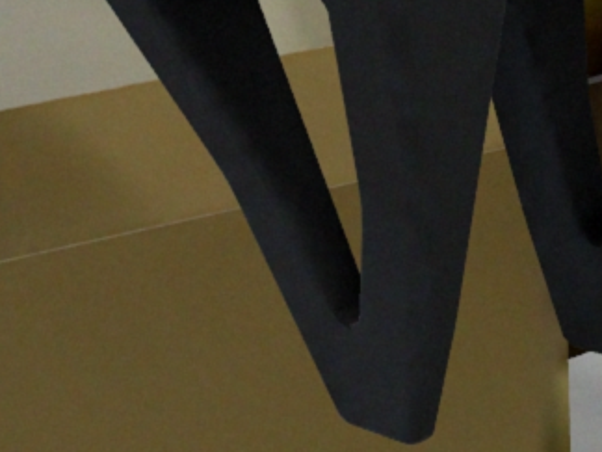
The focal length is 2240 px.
**Tell me how far into the scene the surface at <435, 28> sits, measured from the camera. Report lengths in inches. Number only.**
9

**camera to the surface at <246, 246> distance pls
Report lengths in inches. Number only.**
19

**Between the surface at <307, 25> and the surface at <489, 302>, which is nearer the lens?**
surface at <489, 302>

**For this image, determine the depth of the surface at <580, 125>. Report lengths in inches. Number only.**
11

**How far off is the surface at <489, 302> from the surface at <134, 305>? Report lengths in inches. Number only.**
4

**How far away from the viewer does the surface at <558, 157> sit? Report lengths in inches. Number only.**
11

**Guess how far the surface at <134, 305> is from the lens. Report lengths in inches. Number only.**
18

